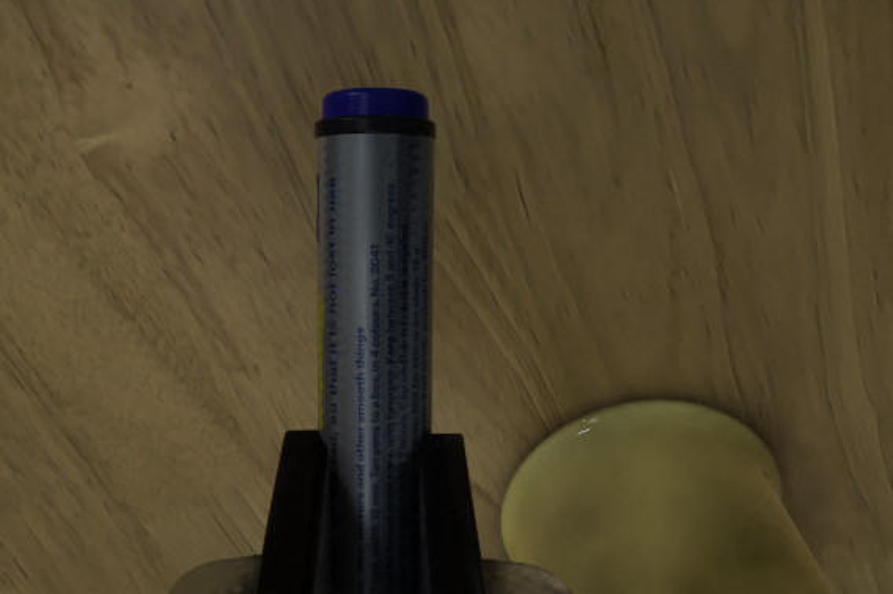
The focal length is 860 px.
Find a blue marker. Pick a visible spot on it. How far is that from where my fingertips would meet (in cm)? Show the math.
Where the fingertips would meet: pixel (376, 479), depth ~ 14.0 cm
Blue marker: pixel (352, 205), depth ~ 12.5 cm
Ahead = object depth - fingertip depth = 12.5 - 14.0 = -1.5 cm
Right of the fingertips ~ -0.3 cm
Down from the fingertips ~ -4.4 cm
Distance = sqrt(ahead**2 + right**2 + down**2) = sqrt((-1.5)**2 + (-0.3)**2 + (-4.4)**2) = 4.7 cm
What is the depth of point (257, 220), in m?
0.248
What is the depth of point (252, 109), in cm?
23.3
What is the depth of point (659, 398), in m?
0.279
